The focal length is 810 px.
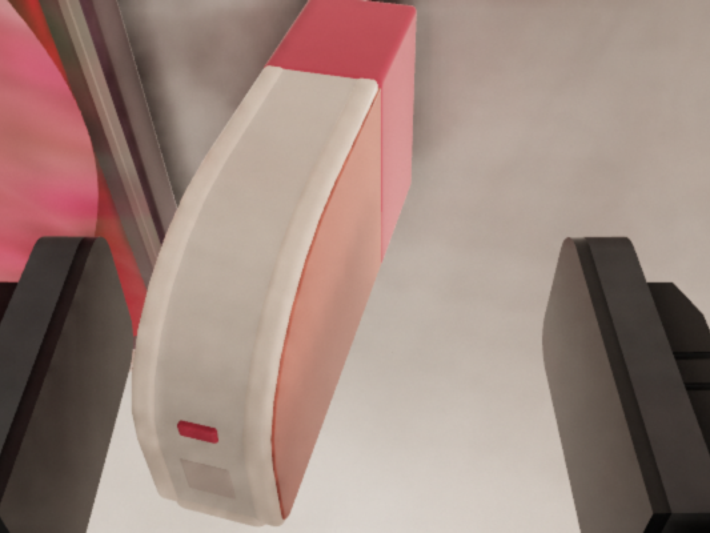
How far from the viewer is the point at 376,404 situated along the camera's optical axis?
19.3cm

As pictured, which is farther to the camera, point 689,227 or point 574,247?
point 689,227

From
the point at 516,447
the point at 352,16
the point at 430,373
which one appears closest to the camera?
the point at 352,16

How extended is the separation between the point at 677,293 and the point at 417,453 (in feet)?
0.413

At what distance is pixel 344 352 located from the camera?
109 millimetres

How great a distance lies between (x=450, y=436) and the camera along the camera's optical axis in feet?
0.664

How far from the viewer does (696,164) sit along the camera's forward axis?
0.464ft

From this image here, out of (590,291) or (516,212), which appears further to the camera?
(516,212)

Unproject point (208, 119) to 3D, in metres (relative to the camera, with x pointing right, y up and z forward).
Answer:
(-0.025, 0.025, 0.137)

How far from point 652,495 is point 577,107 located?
79 millimetres

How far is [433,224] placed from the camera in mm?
152

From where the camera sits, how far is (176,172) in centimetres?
14.5

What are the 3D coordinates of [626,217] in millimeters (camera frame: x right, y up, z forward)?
(50, 9, 150)

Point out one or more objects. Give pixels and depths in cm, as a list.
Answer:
- small curved block (216, 415): 8.3 cm

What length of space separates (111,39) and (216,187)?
0.042m

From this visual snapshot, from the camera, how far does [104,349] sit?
0.097 meters

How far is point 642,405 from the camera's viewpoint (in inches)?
3.02

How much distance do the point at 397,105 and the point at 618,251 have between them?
39mm
